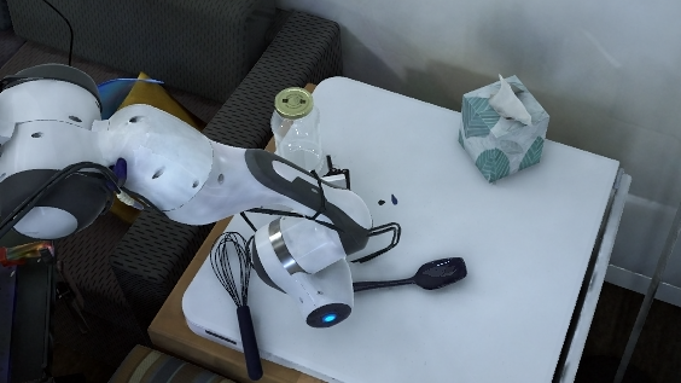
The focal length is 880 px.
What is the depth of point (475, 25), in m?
1.815
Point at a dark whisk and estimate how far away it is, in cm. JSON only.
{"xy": [250, 355], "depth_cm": 137.0}
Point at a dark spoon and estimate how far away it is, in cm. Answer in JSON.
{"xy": [448, 267], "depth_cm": 148.1}
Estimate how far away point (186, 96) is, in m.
2.050
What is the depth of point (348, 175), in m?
1.501
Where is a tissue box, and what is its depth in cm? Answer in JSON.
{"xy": [507, 106], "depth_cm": 152.0}
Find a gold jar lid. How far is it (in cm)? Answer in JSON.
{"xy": [295, 105], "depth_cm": 149.1}
